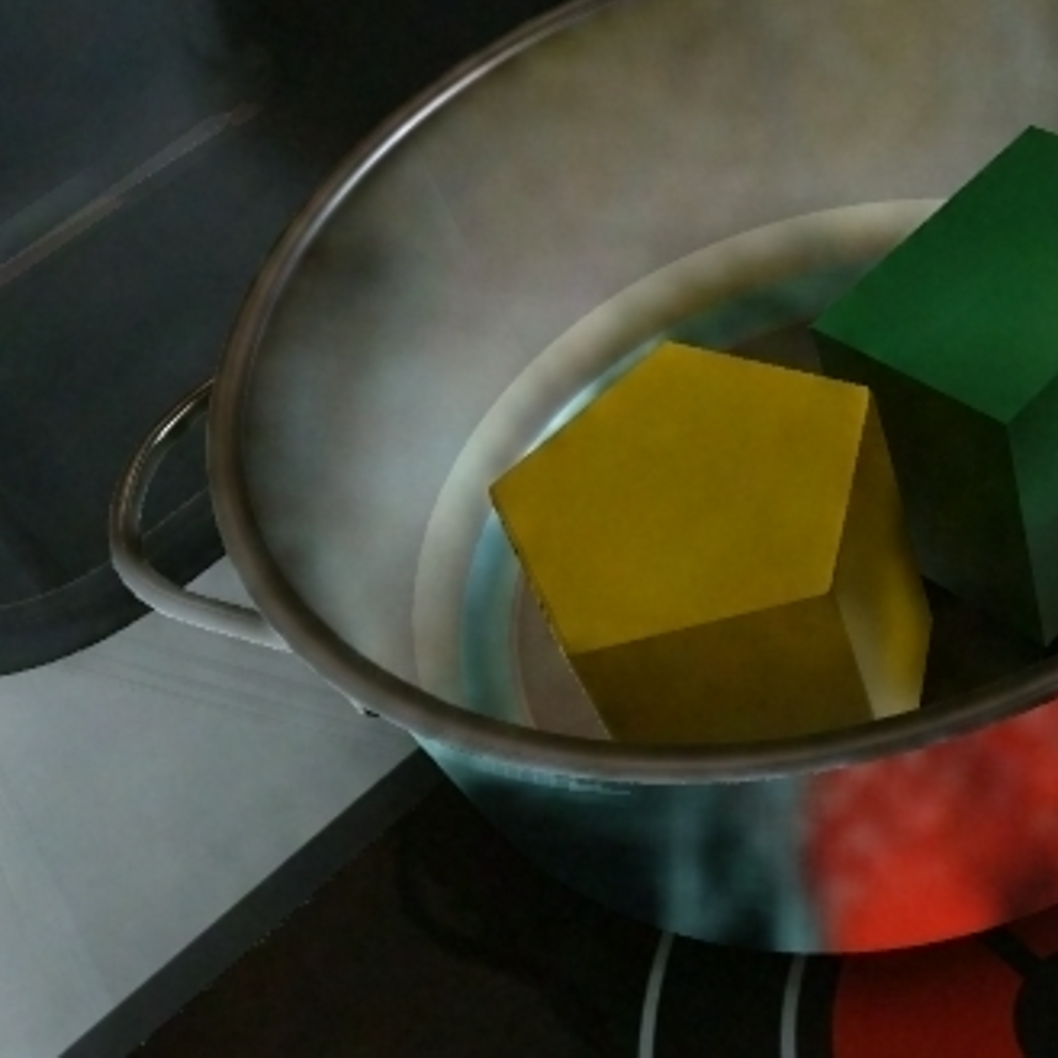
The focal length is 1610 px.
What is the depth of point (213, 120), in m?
0.43
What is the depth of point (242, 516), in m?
0.15
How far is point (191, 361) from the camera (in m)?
0.37
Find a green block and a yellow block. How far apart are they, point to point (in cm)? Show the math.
Green block: at (1014, 490), depth ≈ 16.1 cm
Yellow block: at (763, 590), depth ≈ 14.5 cm
Offset in the image plane ≈ 2.7 cm
Depth offset = 16.1 - 14.5 = 1.6 cm
Straight-line distance = √(offset in the image plane² + depth offset²) = √(2.7² + 1.6²) = 3.1 cm
